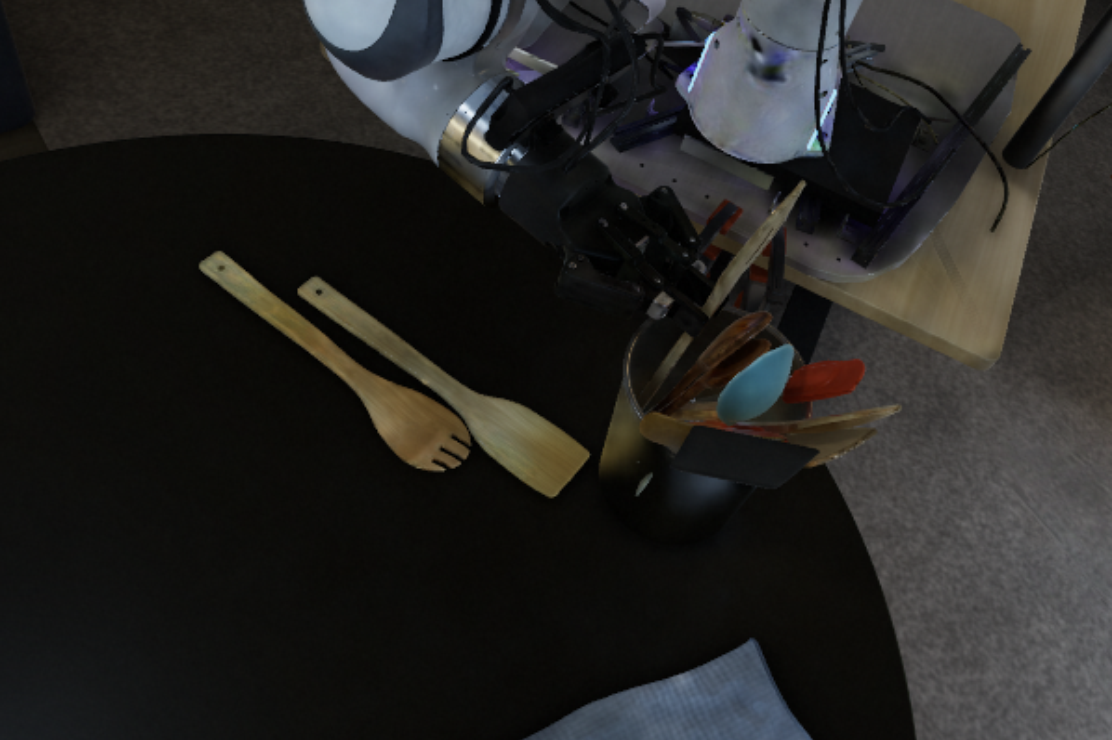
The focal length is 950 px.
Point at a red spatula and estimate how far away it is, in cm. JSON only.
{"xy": [837, 376], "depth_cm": 66.4}
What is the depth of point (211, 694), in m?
0.662
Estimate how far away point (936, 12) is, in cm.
133.4
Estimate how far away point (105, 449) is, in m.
0.743
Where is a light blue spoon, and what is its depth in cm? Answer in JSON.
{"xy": [770, 383], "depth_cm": 56.3}
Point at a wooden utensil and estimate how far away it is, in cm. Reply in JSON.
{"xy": [807, 426], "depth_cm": 58.9}
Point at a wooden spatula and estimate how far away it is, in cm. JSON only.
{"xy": [512, 441], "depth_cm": 80.8}
